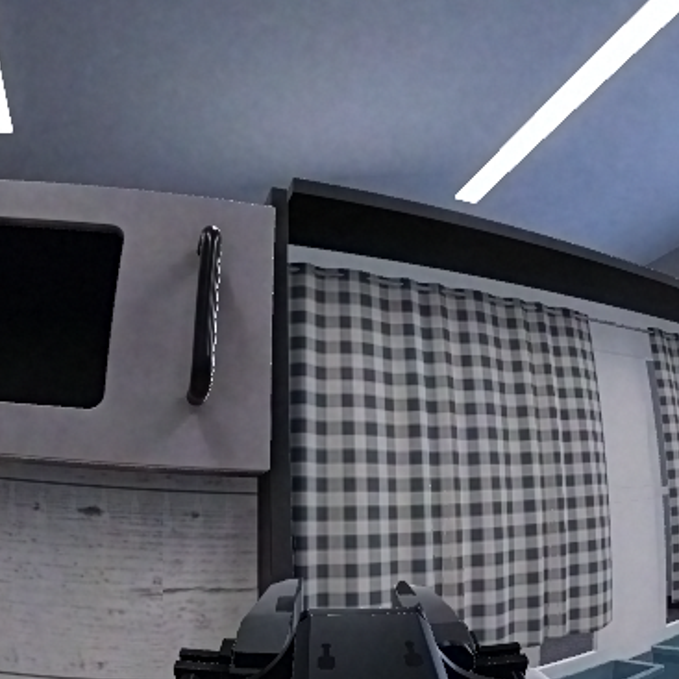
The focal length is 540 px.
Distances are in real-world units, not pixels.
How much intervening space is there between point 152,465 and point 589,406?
0.35 metres

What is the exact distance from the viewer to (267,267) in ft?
0.94

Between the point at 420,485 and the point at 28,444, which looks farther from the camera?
the point at 420,485

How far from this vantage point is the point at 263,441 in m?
0.26

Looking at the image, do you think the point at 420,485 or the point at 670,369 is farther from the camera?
the point at 670,369

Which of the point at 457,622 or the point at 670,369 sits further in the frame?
the point at 670,369

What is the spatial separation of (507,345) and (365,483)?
0.544 ft

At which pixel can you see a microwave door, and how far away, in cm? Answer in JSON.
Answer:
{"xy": [63, 272], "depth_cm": 25.0}

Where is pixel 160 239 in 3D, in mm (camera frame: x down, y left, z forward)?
(-54, 94, 271)

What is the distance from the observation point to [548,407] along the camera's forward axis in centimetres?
39.8

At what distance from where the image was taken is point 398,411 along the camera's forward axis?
355mm

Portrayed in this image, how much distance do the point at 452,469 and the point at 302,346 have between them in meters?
0.13

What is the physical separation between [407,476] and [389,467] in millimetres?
15

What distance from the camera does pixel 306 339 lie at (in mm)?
343

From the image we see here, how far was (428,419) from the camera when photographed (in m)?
0.36

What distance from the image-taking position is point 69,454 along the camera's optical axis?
221 mm

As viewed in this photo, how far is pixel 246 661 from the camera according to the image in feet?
0.39

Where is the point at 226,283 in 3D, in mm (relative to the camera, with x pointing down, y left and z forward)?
(-29, 59, 276)
